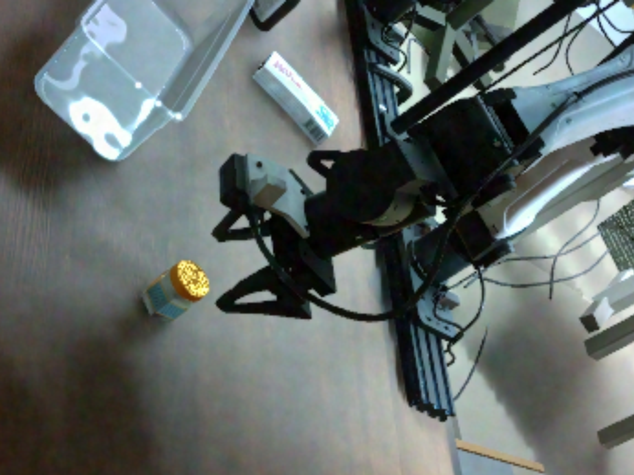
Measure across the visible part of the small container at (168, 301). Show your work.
Real size ≈ 4.0 cm
Opposite edges: (153, 280), (179, 315)
Apparent size = √((179 − 153)² + (315 − 280)²) = 44 px
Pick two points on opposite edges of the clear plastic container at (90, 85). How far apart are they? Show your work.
Real size ≈ 13.8 cm
Opposite edges: (84, 9), (199, 93)
Apparent size = √((199 − 84)² + (93 − 9)²) = 142 px
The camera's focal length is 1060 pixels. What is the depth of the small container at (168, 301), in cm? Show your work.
Depth = focal length × real size / apparent size = 1060 × 4.0 / 44 = 96.4 cm
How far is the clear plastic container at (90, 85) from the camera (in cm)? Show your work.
Depth = focal length × real size / apparent size = 1060 × 13.8 / 142 = 103.0 cm
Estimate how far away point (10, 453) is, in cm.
79.7
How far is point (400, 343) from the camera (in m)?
1.257
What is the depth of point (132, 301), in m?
0.976
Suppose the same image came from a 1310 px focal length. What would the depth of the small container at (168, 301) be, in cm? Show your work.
Depth = focal length × real size / apparent size = 1310 × 4.0 / 44 = 119.1 cm
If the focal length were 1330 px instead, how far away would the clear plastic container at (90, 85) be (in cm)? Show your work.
Depth = focal length × real size / apparent size = 1330 × 13.8 / 142 = 129.3 cm
